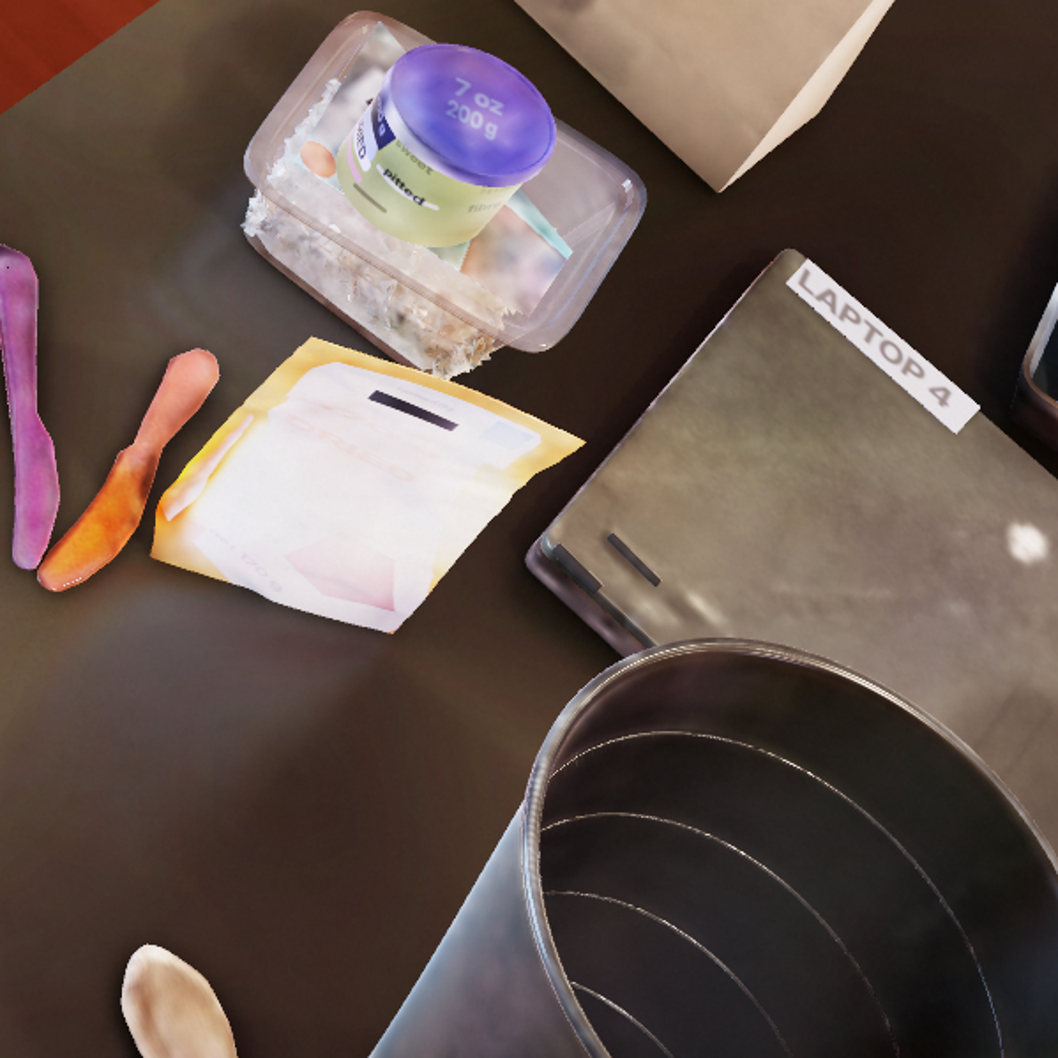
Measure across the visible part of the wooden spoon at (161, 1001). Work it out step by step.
Physical span ≈ 4.5 cm
Edges: (121, 1001), (219, 1001)
Span in pixels = 219 - 121 = 98 px
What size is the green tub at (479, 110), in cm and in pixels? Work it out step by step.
Physical span ≈ 8.8 cm
Edges: (393, 65), (544, 165)
Span in pixels = √((544 - 393)² + (165 - 65)²) = 181 px
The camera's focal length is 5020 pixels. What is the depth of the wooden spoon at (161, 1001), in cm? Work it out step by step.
Distance = focal length · physical span / span in pixels = 5020 · 4.5 / 98 = 230.5 cm
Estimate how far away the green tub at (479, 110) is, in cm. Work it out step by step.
Distance = focal length · physical span / span in pixels = 5020 · 8.8 / 181 = 244.1 cm
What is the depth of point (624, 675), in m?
2.069
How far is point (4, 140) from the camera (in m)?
2.456
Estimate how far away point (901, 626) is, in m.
2.526
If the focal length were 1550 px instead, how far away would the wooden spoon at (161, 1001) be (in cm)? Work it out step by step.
Distance = focal length · physical span / span in pixels = 1550 · 4.5 / 98 = 71.2 cm
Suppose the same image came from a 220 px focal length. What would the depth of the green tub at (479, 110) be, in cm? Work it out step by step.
Distance = focal length · physical span / span in pixels = 220 · 8.8 / 181 = 10.7 cm
